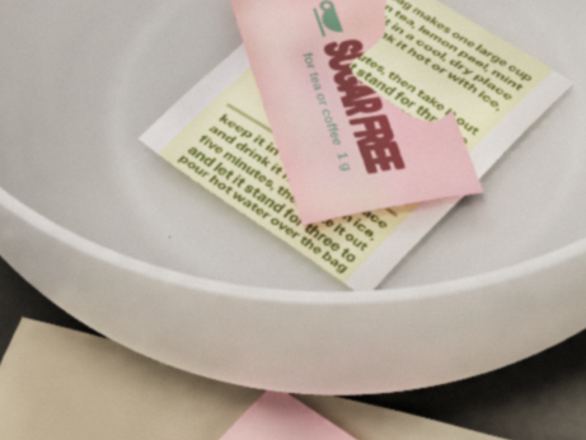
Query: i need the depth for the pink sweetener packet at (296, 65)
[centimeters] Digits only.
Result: 67.4
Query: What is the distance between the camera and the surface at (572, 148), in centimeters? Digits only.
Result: 66.7
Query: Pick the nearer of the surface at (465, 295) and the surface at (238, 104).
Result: surface at (465, 295)
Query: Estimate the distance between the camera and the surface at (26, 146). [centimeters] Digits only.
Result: 66.0
